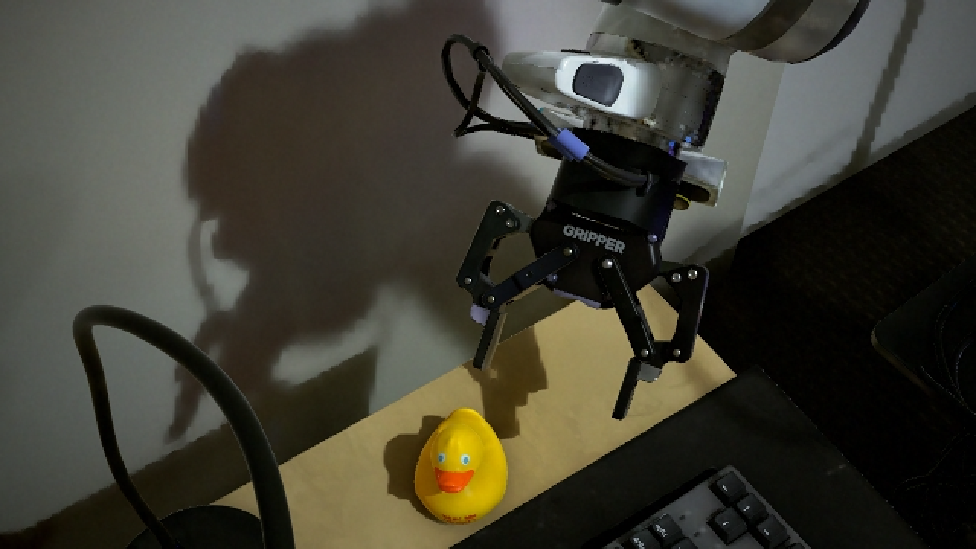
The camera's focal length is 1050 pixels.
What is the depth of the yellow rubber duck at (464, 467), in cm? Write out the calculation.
Physical size ~ 6.9 cm
Endpoints: (425, 507), (497, 436)
Size in the image = sqrt((497 - 425)**2 + (507 - 436)**2) = 101 px
Distance from the camera = focal length * physical size / size in the image = 1050 * 6.9 / 101 = 71.7 cm
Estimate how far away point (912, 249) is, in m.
1.837
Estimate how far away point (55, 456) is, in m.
1.123
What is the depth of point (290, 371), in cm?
126.2
